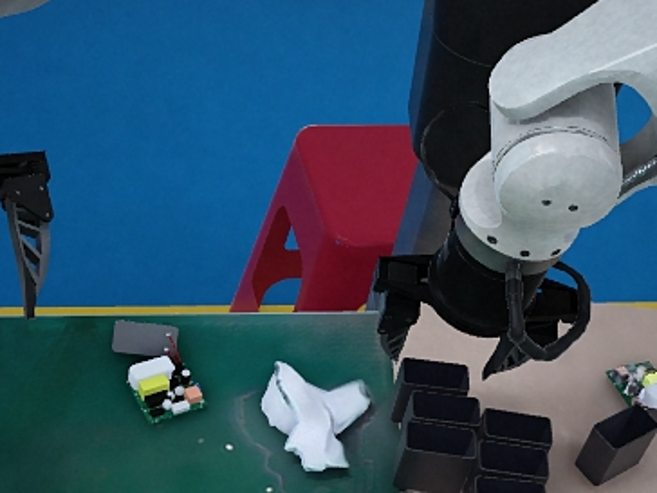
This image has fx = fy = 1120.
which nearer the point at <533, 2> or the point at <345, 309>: point at <533, 2>
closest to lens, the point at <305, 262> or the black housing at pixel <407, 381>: black housing at pixel <407, 381>
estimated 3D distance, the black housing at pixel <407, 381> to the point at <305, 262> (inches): 27.7
